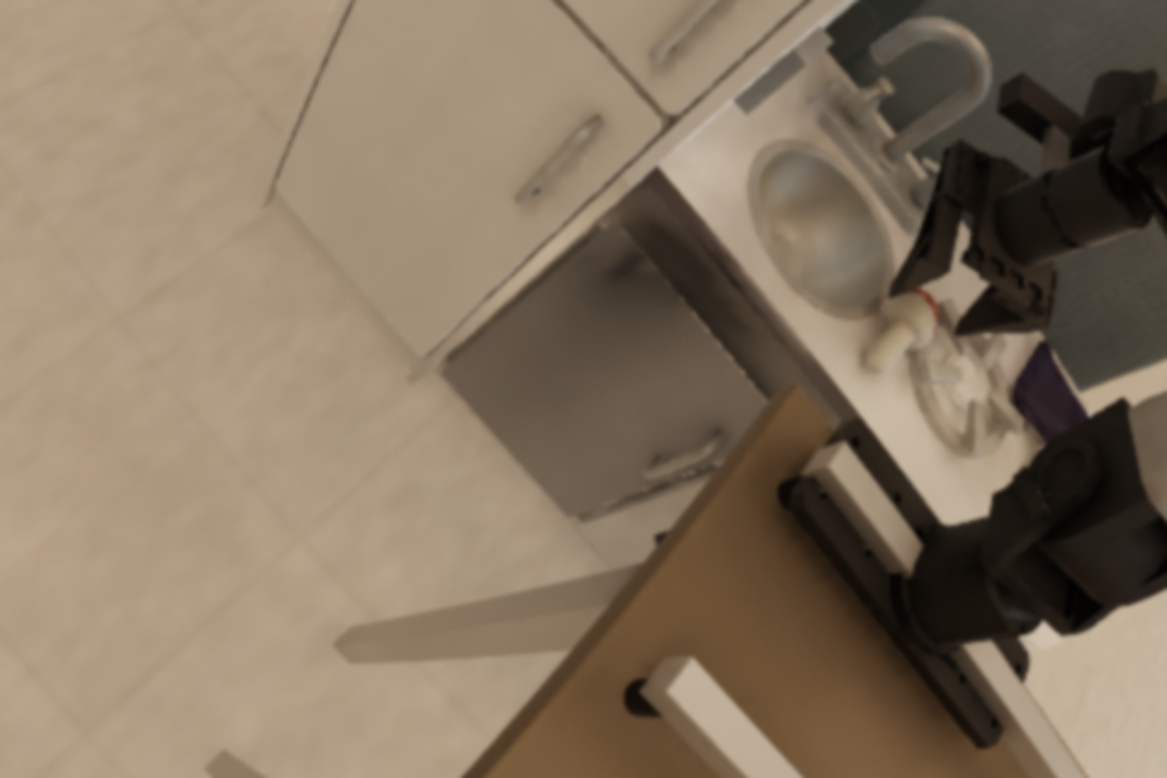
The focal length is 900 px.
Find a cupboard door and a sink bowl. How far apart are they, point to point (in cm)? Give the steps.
Cupboard door: at (584, 363), depth ~ 81.0 cm
Sink bowl: at (801, 224), depth ~ 75.7 cm
Offset across the image ~ 22.4 cm
Depth offset = 81.0 - 75.7 = 5.3 cm
Distance = sqrt(offset across the image**2 + depth offset**2) = sqrt(22.4**2 + 5.3**2) = 23.0 cm
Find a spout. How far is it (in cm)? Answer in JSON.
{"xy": [929, 30], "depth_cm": 61.9}
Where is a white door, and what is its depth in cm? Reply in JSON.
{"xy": [433, 117], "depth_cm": 73.2}
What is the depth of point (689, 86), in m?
0.55
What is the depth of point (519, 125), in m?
0.67
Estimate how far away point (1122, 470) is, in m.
0.32
